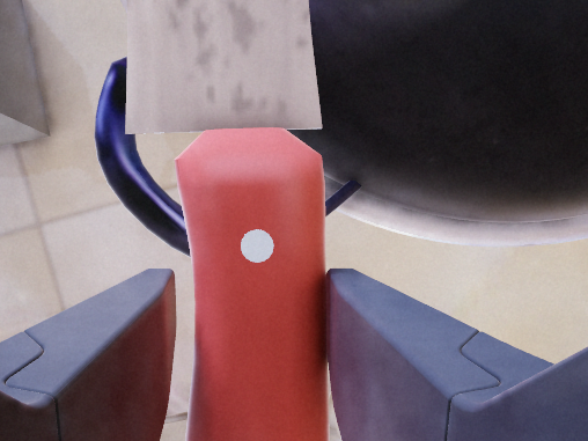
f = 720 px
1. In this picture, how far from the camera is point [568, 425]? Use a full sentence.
From the look of it, point [568, 425] is 4.4 cm from the camera.
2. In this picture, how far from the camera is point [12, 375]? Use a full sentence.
From the look of it, point [12, 375] is 6.3 cm from the camera.
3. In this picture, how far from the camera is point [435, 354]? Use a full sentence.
From the look of it, point [435, 354] is 7.0 cm from the camera.
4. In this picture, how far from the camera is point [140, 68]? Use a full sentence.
From the look of it, point [140, 68] is 11.0 cm from the camera.
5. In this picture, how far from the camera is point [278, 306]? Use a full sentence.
From the look of it, point [278, 306] is 10.4 cm from the camera.
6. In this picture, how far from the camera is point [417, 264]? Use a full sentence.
From the look of it, point [417, 264] is 73.0 cm from the camera.
